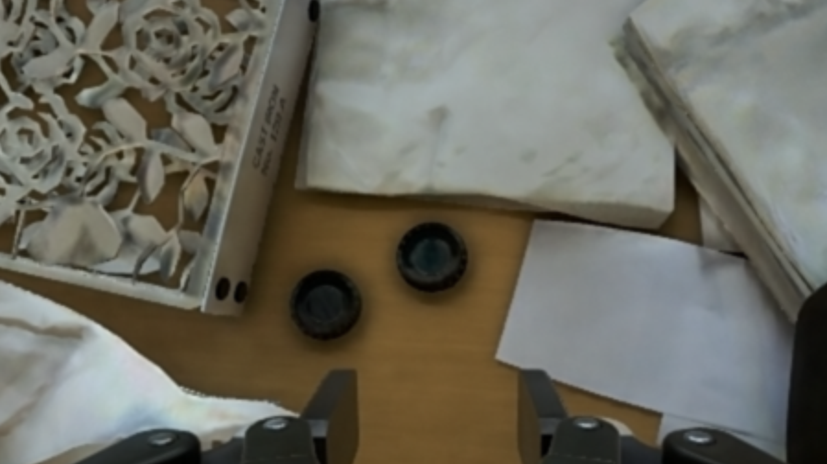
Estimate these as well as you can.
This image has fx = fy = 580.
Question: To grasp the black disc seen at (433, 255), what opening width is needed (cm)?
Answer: 3.2

